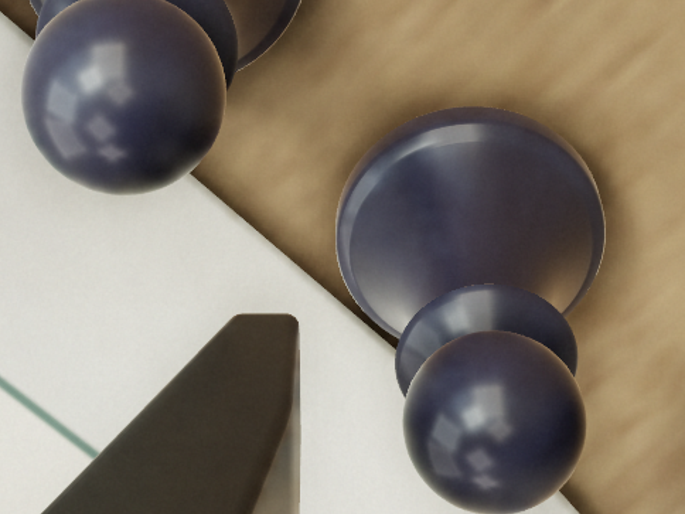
<question>What's the camera depth reading for point (241,13)? Give it in cm. Digits only.</question>
<answer>11.4</answer>
<question>Give me the depth of point (527,320). Give it in cm. Digits only.</question>
<answer>11.2</answer>
<question>Would you say point (391,402) lies more than 7 cm from where the camera is?</question>
<answer>Yes</answer>
<question>How far back from the lens is point (657,281)? Give it in cm. Digits only.</question>
<answer>13.7</answer>
<question>In this picture, how far from the camera is point (181,316)? Give it in cm. Digits only.</question>
<answer>13.6</answer>
<question>What's the z-distance of point (9,238) from the camera? Give it in cm. Digits only.</question>
<answer>13.3</answer>
